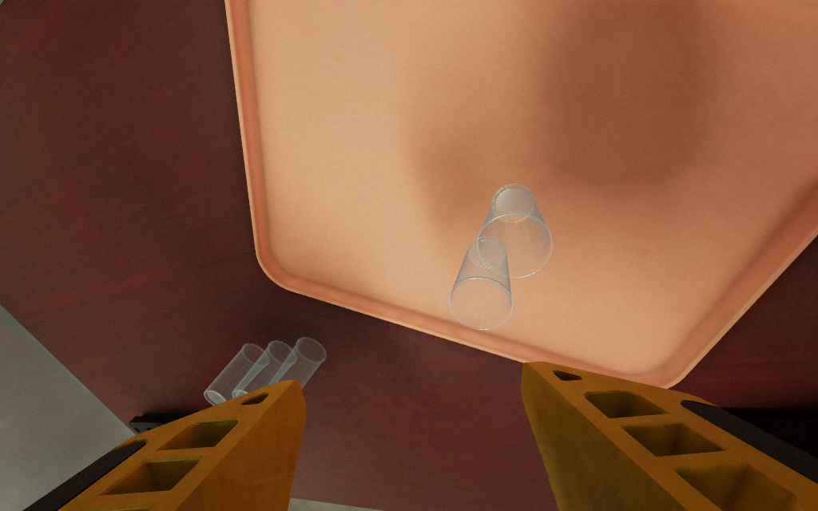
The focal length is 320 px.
What does the clear cup at (503,240) measure across? About 31 millimeters
What depth does the camera see the clear cup at (503,240) at? About 171 millimeters
